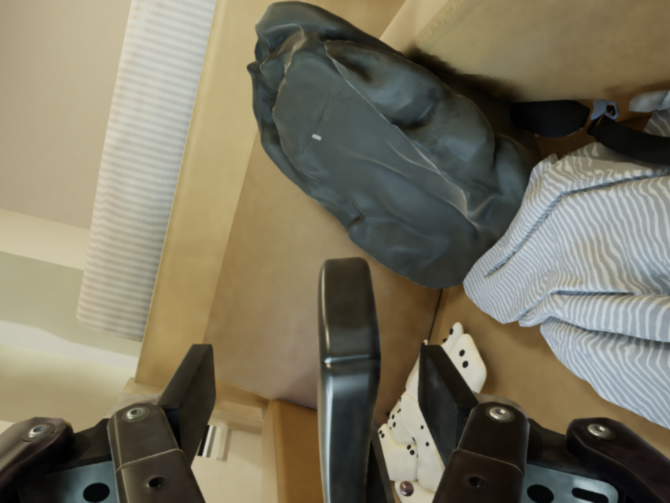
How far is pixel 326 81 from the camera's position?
0.554m

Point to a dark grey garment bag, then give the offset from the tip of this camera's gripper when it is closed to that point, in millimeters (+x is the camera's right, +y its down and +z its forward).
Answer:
(324, 106), offset (-8, -238, 445)

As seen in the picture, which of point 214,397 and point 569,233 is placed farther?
point 569,233

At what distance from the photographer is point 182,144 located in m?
0.965

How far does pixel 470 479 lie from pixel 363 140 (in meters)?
0.547

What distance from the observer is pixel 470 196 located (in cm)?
51.6

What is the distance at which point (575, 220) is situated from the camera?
1.363 ft

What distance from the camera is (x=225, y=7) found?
917 mm

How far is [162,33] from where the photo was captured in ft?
3.008

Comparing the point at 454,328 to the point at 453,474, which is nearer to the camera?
the point at 453,474

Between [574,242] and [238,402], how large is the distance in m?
0.915

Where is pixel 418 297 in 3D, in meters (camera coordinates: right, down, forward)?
(0.159, 0.088, 0.838)

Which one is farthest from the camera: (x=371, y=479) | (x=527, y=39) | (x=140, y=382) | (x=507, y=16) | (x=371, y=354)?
(x=140, y=382)

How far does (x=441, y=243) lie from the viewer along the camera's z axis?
2.312 ft

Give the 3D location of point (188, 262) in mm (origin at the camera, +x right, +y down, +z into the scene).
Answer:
(-349, 27, 1007)

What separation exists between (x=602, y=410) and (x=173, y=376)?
1.470ft

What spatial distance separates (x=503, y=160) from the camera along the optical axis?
19.94 inches

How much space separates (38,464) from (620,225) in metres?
0.426
